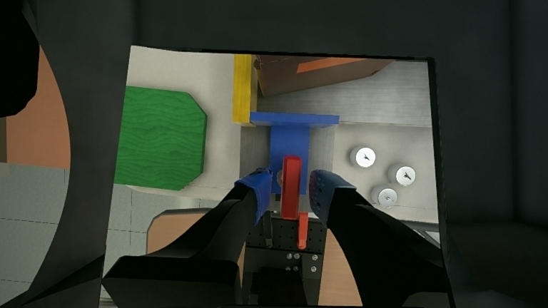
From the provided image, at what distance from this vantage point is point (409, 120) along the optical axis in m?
0.164

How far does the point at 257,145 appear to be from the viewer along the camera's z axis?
168 mm

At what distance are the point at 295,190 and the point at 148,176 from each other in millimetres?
197

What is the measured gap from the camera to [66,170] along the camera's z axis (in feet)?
3.981

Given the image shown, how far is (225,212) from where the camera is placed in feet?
0.223

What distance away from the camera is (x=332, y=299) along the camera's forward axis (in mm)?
454

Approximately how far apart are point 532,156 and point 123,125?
29.2 cm

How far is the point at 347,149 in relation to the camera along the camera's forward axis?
227 mm

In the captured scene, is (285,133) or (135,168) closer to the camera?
(285,133)

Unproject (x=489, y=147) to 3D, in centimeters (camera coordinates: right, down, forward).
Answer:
(2.5, -0.1, 2.1)

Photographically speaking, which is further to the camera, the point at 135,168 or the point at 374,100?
the point at 135,168

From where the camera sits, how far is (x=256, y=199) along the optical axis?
10.4 cm

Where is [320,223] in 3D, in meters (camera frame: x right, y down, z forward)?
(0.111, 0.165, 0.431)

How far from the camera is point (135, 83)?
22.5 centimetres

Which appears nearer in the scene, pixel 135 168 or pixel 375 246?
pixel 375 246

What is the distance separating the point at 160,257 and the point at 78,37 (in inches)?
1.84

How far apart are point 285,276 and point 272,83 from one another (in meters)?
0.418
